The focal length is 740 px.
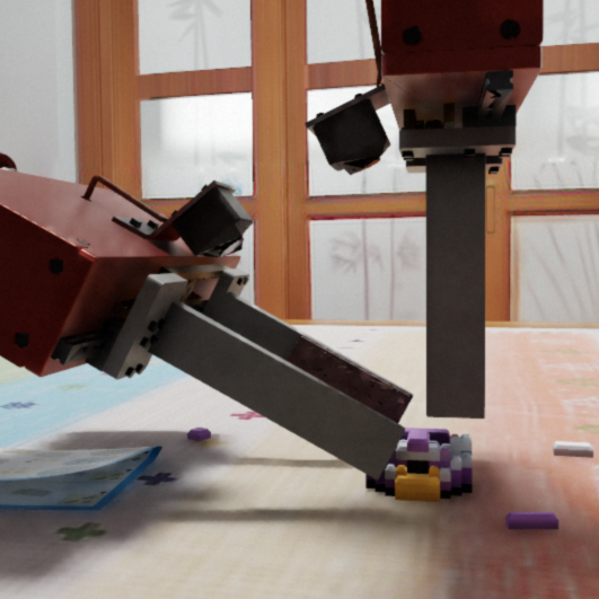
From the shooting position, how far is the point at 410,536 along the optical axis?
23.9cm

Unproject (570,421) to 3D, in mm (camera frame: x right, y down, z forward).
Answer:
(144, 64, 394)

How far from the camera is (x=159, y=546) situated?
234 millimetres

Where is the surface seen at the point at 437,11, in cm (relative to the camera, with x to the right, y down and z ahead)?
(3.7, -7.7, 19.7)

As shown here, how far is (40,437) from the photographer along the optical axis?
37.5 cm

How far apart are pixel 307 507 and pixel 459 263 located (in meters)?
0.102

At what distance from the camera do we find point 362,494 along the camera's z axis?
28.0cm

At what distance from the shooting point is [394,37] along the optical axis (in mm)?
200

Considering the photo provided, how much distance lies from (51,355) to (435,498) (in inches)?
5.64

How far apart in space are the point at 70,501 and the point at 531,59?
216 millimetres

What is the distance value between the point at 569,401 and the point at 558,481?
165mm

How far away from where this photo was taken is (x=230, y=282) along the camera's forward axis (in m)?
0.333

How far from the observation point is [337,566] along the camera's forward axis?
8.53 inches

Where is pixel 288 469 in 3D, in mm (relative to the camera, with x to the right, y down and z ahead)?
(-5, 71, 313)

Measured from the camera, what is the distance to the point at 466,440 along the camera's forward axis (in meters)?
0.280

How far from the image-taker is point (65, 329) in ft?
0.760
